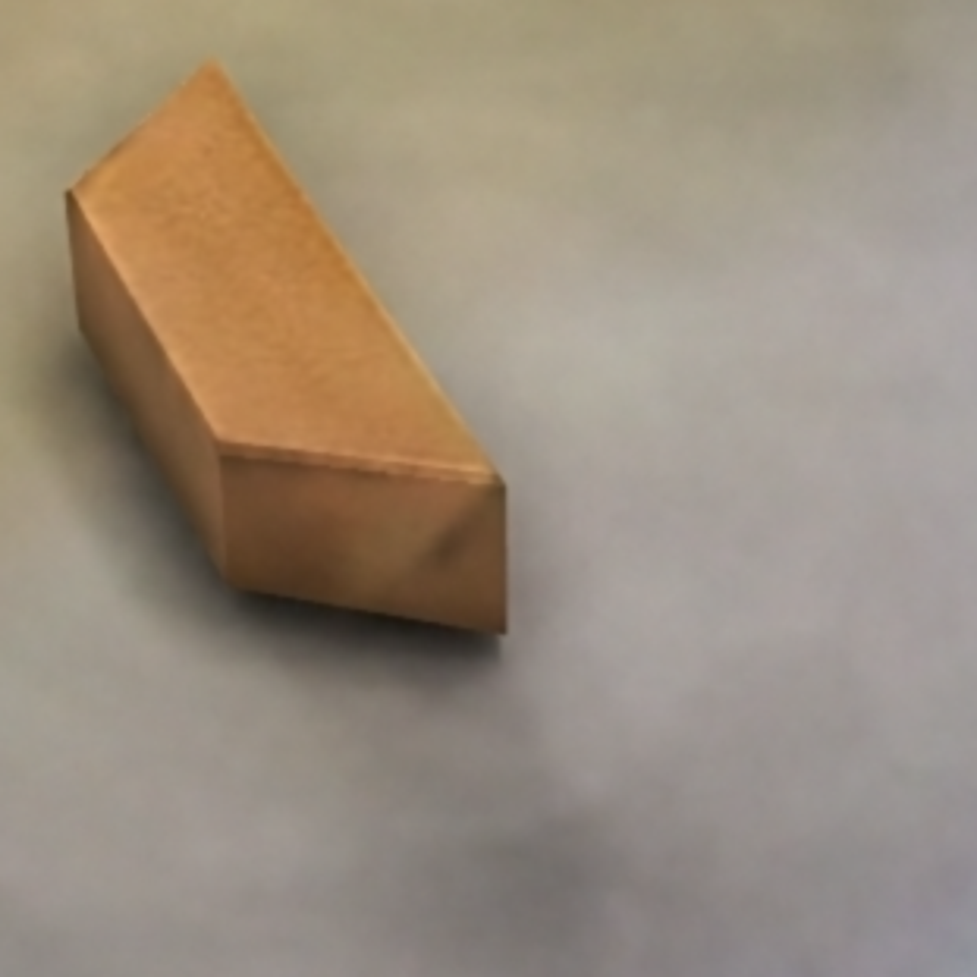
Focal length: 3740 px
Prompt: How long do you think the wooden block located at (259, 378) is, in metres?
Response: About 0.055m

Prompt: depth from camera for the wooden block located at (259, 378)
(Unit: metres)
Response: About 0.338m

